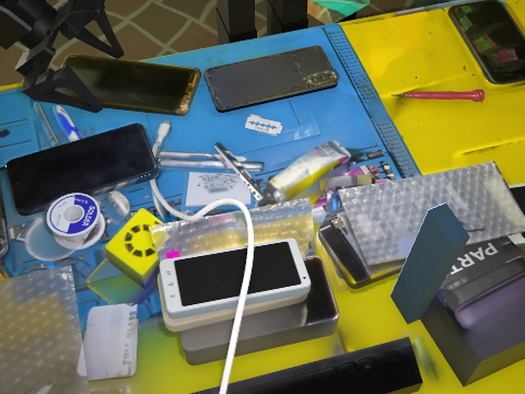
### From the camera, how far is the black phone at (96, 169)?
30.1 inches from the camera.

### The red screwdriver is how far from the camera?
Approximately 34.0 inches.

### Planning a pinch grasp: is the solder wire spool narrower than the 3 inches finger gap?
Yes.

